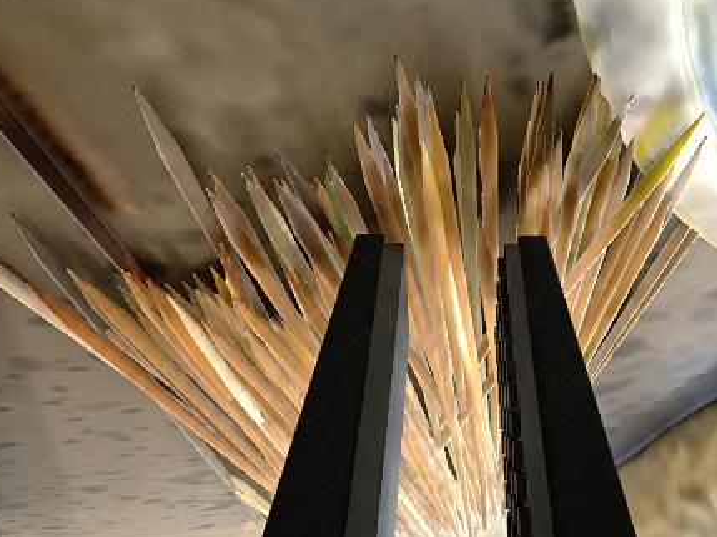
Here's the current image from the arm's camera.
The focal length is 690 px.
Could you tell me how far to the left or right the surface at (x=222, y=359) is from the fingers?
0.047 m to the left, approximately.
How far is the fingertip position from the surface at (x=478, y=406)?
roughly 0.095 m
Is the robot's tool lined up with the surface at (x=694, y=59), allowing 0.022 m of error?
nope
how much further does the gripper need to advance to be level with the surface at (x=694, y=59)
Still 0.023 m.
What's the range from the camera to the surface at (x=222, y=359)?
About 0.141 m.
